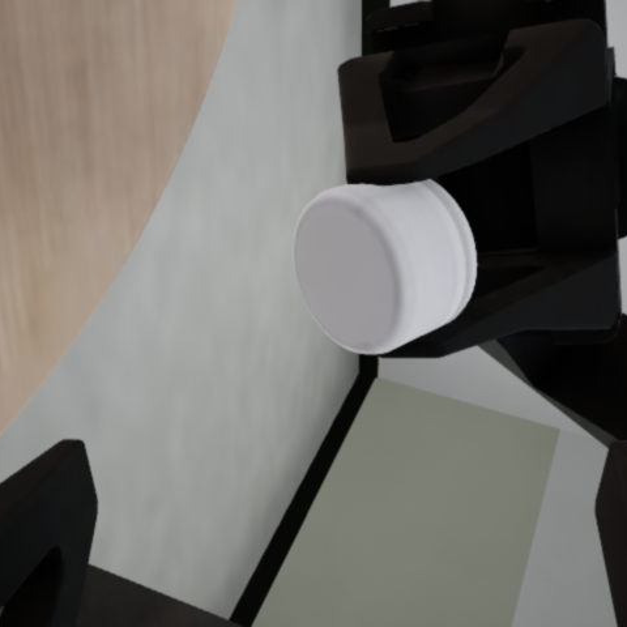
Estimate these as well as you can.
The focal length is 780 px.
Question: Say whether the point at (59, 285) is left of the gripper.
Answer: Yep.

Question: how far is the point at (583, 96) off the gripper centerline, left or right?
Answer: That's 5.5 centimetres right.

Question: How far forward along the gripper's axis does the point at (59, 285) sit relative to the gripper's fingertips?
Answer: That'd be 26.5 centimetres.

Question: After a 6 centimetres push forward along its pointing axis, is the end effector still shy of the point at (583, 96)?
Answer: Yep.

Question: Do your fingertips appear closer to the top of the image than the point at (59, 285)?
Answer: Nope.

